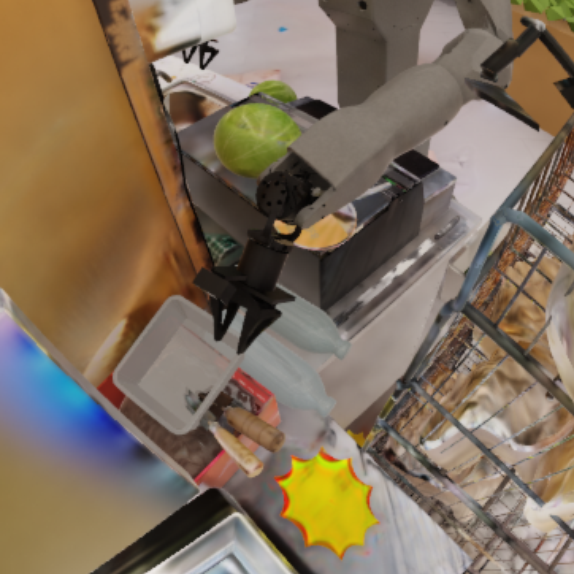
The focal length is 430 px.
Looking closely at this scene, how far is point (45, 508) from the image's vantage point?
0.252 m

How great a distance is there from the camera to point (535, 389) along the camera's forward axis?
0.448 metres

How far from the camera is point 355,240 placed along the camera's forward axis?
72.9 cm

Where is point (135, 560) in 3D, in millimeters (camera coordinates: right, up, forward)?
(-201, -374, 483)

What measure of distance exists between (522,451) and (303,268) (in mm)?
470

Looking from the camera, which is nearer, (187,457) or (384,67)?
(187,457)

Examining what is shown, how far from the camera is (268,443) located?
54.1 cm

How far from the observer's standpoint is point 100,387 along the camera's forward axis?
653mm

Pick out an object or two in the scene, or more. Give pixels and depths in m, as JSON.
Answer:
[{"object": "yellow starburst price tag", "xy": [333, 506], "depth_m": 0.632}, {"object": "grey tub", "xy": [162, 348], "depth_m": 0.690}]

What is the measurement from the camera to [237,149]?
720 mm

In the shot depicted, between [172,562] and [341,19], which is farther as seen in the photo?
[341,19]

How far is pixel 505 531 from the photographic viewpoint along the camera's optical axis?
458 mm

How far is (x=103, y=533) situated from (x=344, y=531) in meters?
0.428

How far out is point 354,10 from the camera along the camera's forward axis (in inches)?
35.18

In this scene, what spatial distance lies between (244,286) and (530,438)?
1.302 feet

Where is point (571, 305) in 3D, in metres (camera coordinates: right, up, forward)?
(0.166, -0.009, 0.215)

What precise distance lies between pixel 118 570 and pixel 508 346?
0.555 metres

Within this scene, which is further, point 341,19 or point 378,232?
point 341,19
